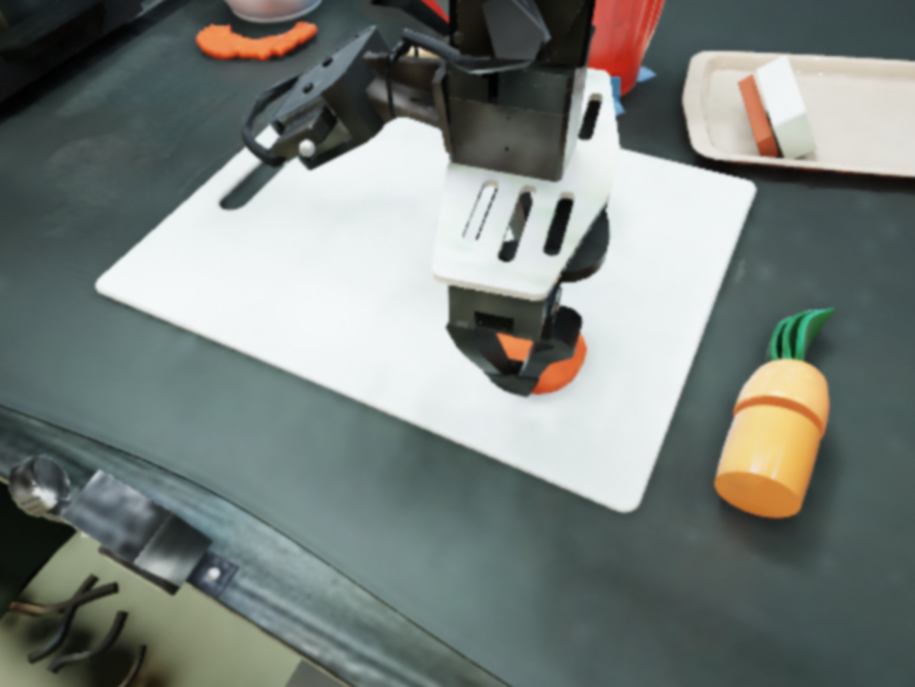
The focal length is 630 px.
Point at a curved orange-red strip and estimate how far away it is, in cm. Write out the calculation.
Location: (210, 43)
Edge pixels: (197, 43), (304, 41)
Size in the image = √((304 - 197)² + (43 - 41)²) = 107 px
Physical size ≈ 9.9 cm
Distance from the camera = focal length · physical size / size in the image = 630 · 9.9 / 107 = 58.3 cm
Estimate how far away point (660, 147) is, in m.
0.474
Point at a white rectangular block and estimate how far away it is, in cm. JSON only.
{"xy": [781, 119], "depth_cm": 42.6}
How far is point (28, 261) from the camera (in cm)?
43.5
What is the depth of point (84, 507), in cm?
26.8
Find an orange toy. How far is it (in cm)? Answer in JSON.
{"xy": [800, 390], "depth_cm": 29.8}
